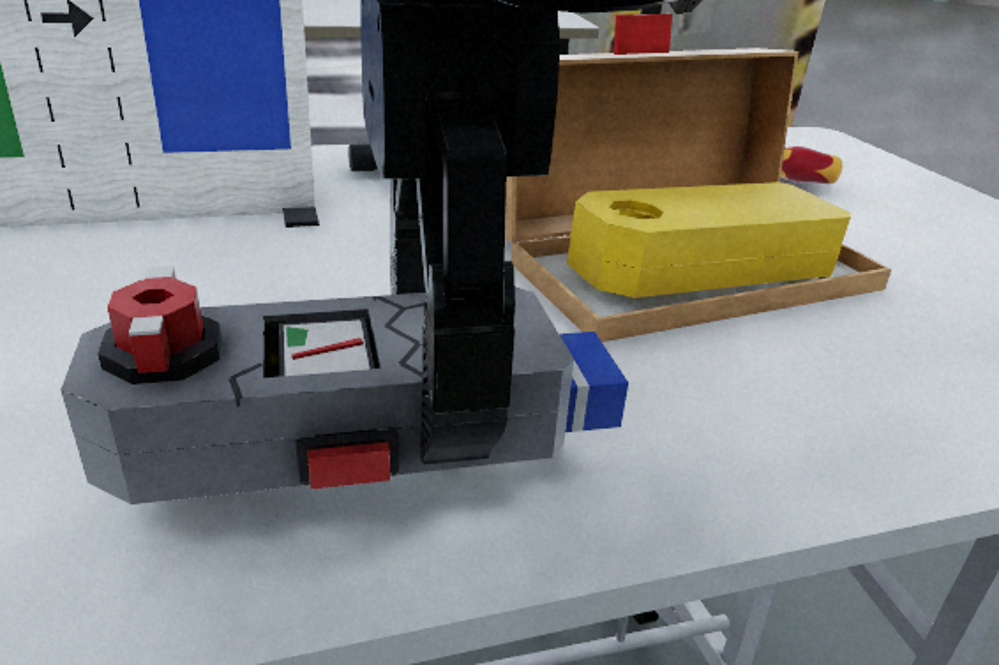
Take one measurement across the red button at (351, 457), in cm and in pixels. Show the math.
Real size ≈ 3.8 cm
Opposite edges: (298, 463), (398, 453)
Size in the image = sqrt((398 - 298)^2 + (463 - 453)^2) = 100 px
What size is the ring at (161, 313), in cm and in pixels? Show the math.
Real size ≈ 3.5 cm
Opposite edges: (119, 347), (195, 286)
Size in the image = sqrt((195 - 119)^2 + (347 - 286)^2) = 97 px
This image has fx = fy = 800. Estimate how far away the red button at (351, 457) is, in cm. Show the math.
Depth = focal length * real size / size in the image = 800 * 3.8 / 100 = 30.4 cm
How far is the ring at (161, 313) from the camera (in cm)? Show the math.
Depth = focal length * real size / size in the image = 800 * 3.5 / 97 = 28.9 cm
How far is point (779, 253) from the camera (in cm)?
53.3
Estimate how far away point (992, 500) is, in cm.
37.2
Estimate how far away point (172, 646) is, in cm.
28.1
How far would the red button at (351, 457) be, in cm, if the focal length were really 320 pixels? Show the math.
Depth = focal length * real size / size in the image = 320 * 3.8 / 100 = 12.2 cm
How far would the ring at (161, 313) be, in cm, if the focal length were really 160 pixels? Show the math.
Depth = focal length * real size / size in the image = 160 * 3.5 / 97 = 5.8 cm
